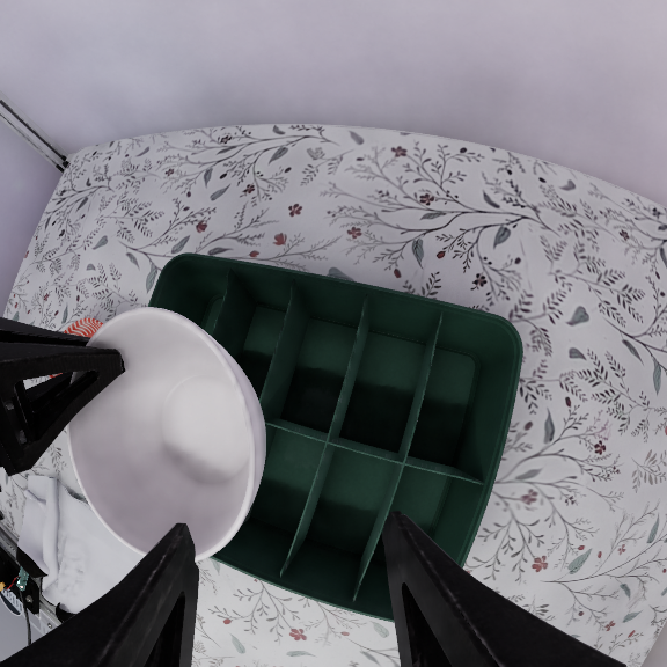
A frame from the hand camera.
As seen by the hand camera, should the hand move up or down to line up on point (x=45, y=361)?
Up
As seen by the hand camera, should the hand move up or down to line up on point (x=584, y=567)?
Down
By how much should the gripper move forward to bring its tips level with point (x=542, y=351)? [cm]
18.7 centimetres
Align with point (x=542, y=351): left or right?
Right
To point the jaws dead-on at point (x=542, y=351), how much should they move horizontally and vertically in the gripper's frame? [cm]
Right 24.8 centimetres, then down 2.8 centimetres
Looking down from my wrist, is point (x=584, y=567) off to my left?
No
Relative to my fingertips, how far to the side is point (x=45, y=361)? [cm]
Left 10.7 centimetres
